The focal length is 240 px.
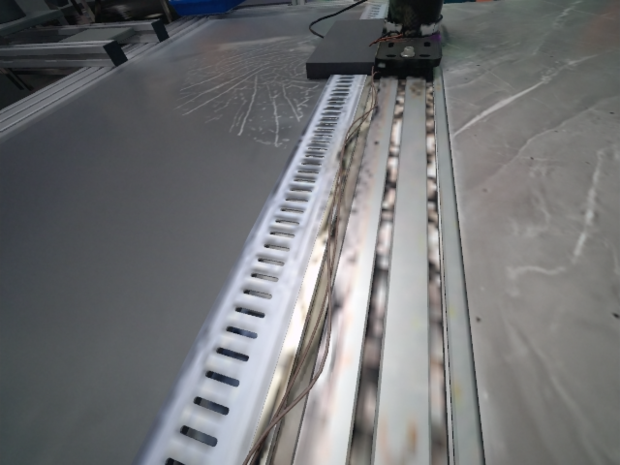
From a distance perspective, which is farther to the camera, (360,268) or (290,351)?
(360,268)

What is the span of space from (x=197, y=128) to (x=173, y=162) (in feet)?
0.201

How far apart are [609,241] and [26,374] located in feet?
1.093

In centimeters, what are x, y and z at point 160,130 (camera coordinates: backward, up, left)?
(-28.0, 11.9, 17.4)

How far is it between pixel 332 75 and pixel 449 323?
0.313m

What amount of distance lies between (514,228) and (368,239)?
0.091m

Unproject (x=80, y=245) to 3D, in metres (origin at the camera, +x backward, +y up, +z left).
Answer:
(-0.183, -0.010, 0.174)

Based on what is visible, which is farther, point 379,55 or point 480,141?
point 379,55

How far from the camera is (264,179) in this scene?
0.208 meters

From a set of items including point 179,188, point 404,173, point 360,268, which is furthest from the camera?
point 179,188

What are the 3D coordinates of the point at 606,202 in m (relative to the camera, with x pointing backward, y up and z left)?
(-0.155, 0.019, -0.191)

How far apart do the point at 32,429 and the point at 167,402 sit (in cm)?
6.8

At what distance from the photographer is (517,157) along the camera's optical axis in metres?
0.188

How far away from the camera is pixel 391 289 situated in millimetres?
132

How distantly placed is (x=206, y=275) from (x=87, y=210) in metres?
0.142

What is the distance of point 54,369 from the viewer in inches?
5.12

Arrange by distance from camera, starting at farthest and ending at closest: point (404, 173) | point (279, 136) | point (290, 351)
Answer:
point (279, 136), point (404, 173), point (290, 351)

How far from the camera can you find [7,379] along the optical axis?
0.129 m

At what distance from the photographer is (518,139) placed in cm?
20.1

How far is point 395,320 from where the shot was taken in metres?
0.122

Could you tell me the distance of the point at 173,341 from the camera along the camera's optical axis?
0.133m

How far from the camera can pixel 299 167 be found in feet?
0.666

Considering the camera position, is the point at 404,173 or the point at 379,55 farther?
the point at 379,55
